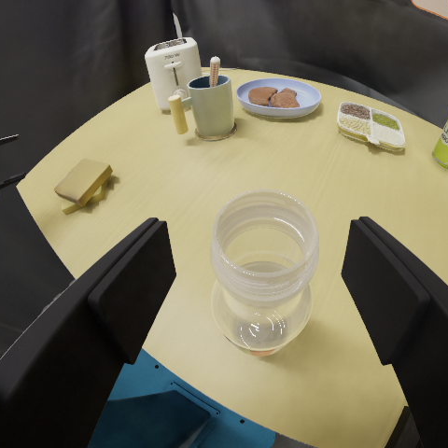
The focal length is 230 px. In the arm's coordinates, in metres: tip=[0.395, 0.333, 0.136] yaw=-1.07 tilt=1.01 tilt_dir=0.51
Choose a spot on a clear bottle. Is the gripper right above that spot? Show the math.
Clear bottle: at (255, 225)
Where the gripper would land: (258, 326)
Offset right in the image: about -0.001 m
Offset up in the image: about 0.015 m
Image right, in the arm's axes = (cos(yaw), sin(yaw)) = (cos(-1.07), sin(-1.07)) = (0.480, -0.877)
Image up, in the arm's axes = (-sin(yaw), cos(yaw)) = (0.877, 0.480)
Move = offset right * image right + offset up * image up = -0.001 * (0.480, -0.877) + 0.015 * (0.877, 0.480) = (0.013, 0.008) m
New position = tip + move = (0.395, 0.333) + (0.013, 0.008) = (0.408, 0.341) m
Distance to move = sqrt(0.013^2 + 0.008^2) = 0.015 m
Lined up (within 0.02 m)? 0.015 < 0.02, so yes
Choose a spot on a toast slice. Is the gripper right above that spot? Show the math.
Toast slice: at (98, 195)
Where the gripper would land: (258, 326)
Offset right in the image: about -0.277 m
Offset up in the image: about 0.194 m
Image right, in the arm's axes = (cos(yaw), sin(yaw)) = (cos(-1.07), sin(-1.07)) = (0.480, -0.877)
Image up, in the arm's axes = (-sin(yaw), cos(yaw)) = (0.877, 0.480)
Move = offset right * image right + offset up * image up = -0.277 * (0.480, -0.877) + 0.194 * (0.877, 0.480) = (0.037, 0.336) m
New position = tip + move = (0.395, 0.333) + (0.037, 0.336) = (0.432, 0.669) m
Distance to move = sqrt(0.037^2 + 0.336^2) = 0.338 m
Lined up (within 0.02 m)? 0.338 >= 0.02, so no
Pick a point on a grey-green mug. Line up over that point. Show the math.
Grey-green mug: at (203, 107)
Where the gripper would land: (258, 326)
Offset right in the image: about -0.095 m
Offset up in the image: about 0.349 m
Image right, in the arm's axes = (cos(yaw), sin(yaw)) = (cos(-1.07), sin(-1.07)) = (0.480, -0.877)
Image up, in the arm's axes = (-sin(yaw), cos(yaw)) = (0.877, 0.480)
Move = offset right * image right + offset up * image up = -0.095 * (0.480, -0.877) + 0.349 * (0.877, 0.480) = (0.260, 0.251) m
New position = tip + move = (0.395, 0.333) + (0.260, 0.251) = (0.655, 0.584) m
Distance to move = sqrt(0.260^2 + 0.251^2) = 0.361 m
Lined up already (within 0.02 m)? 0.361 >= 0.02, so no
